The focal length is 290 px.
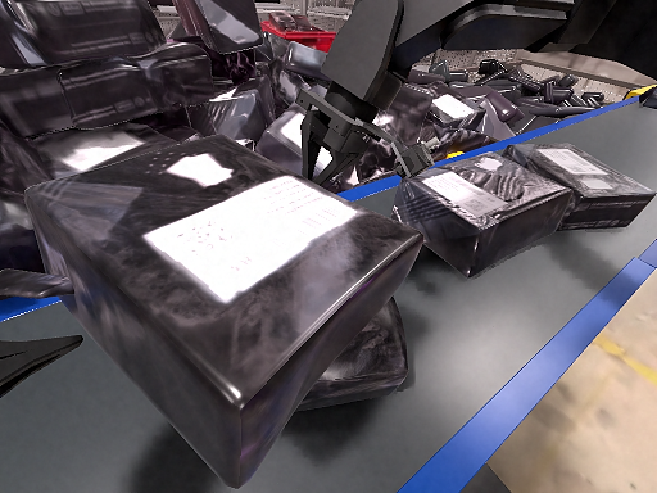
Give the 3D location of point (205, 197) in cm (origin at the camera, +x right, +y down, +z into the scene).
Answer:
(-11.8, -4.7, 27.9)

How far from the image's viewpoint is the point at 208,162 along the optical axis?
0.321 metres

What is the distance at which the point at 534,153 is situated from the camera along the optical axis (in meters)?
0.829

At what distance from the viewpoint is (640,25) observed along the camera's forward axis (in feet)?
1.089

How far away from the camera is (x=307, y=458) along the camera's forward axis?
361mm

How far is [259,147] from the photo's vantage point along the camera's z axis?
0.814 metres

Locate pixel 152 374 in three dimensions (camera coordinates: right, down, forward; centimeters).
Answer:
(-13.1, 9.5, 21.5)

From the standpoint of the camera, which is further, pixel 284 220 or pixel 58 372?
pixel 58 372

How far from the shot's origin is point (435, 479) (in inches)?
13.93

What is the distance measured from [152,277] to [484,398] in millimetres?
465

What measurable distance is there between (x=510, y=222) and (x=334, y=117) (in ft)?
1.526

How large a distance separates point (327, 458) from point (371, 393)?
9.4 cm

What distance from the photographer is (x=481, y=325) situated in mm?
520

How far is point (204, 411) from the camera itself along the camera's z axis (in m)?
0.173

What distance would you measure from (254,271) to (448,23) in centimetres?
25.1

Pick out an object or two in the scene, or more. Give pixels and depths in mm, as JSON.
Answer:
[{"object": "boxy black grey parcel", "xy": [488, 191], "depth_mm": 626}]

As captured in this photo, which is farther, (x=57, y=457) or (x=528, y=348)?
(x=528, y=348)
